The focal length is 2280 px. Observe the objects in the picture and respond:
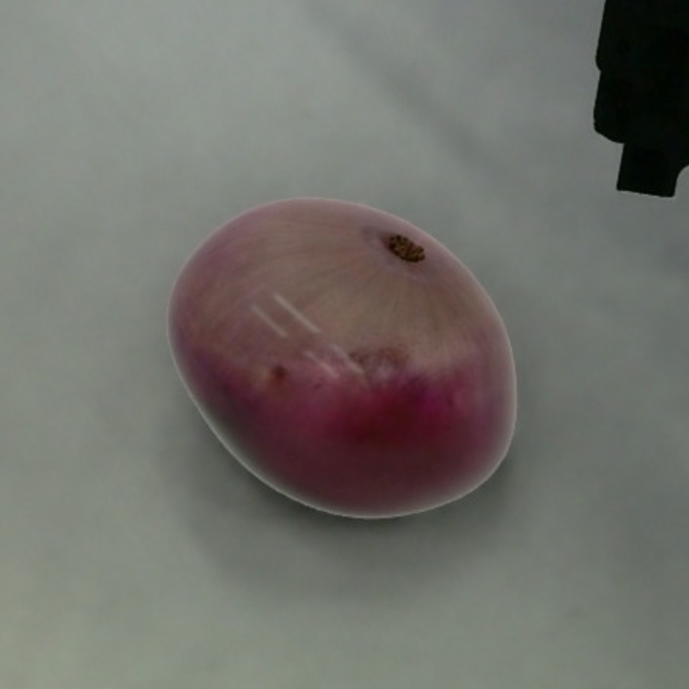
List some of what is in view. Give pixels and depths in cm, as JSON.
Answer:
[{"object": "purple onion", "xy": [358, 367], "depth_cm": 48.5}]

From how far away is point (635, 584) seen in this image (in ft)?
1.73

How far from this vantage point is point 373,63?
2.072ft

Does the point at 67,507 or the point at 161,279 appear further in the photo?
the point at 161,279

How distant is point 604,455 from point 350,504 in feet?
0.26

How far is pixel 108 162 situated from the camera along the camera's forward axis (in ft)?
1.99

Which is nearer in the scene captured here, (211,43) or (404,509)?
(404,509)

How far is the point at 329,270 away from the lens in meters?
0.49

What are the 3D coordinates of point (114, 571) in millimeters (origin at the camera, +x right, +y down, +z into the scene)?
(-53, 52, 526)

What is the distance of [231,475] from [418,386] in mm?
72

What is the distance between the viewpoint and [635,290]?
1.913ft

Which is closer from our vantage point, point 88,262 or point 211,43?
point 88,262

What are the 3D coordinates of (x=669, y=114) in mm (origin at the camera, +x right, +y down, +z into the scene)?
(52, -37, 365)

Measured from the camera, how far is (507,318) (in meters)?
0.58

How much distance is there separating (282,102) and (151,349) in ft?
0.30

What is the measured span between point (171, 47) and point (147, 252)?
0.07 m

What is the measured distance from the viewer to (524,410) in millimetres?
558

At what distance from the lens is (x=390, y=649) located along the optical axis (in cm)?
51.5
